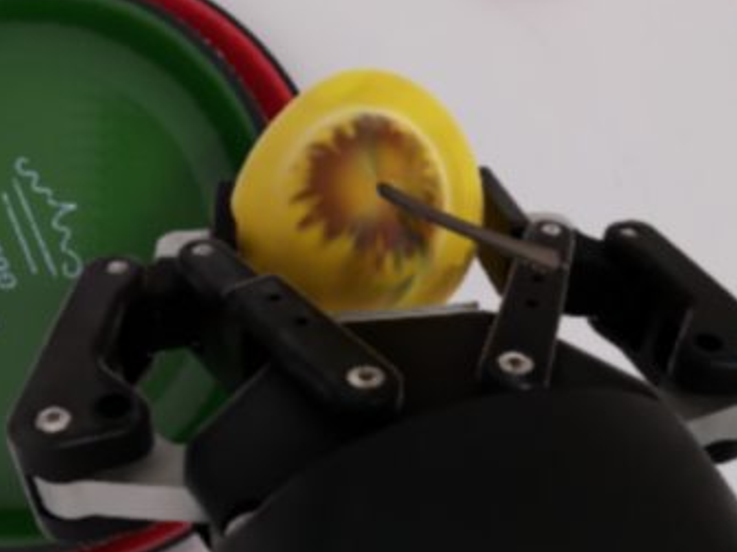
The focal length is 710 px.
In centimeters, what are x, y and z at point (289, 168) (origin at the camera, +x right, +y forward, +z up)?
(-1.7, 14.8, 2.3)

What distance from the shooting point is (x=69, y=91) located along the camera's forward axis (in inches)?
10.32

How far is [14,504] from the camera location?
23.3 centimetres

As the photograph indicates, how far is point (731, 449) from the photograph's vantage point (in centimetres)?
13.0

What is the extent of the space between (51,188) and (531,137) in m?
0.202

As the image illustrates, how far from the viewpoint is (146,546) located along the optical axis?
0.750ft

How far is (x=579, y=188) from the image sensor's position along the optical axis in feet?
0.986

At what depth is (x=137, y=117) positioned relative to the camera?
0.265 meters

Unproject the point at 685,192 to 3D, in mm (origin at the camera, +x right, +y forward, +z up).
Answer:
(148, 309, 33)

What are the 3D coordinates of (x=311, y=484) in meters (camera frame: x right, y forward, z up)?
(-0.006, 0.079, -0.024)

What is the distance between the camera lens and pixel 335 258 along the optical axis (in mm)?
139

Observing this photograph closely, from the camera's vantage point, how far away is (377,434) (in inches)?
3.15

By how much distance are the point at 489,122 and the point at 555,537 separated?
0.255m

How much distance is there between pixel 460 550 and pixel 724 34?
0.350 metres

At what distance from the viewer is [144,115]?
265 mm
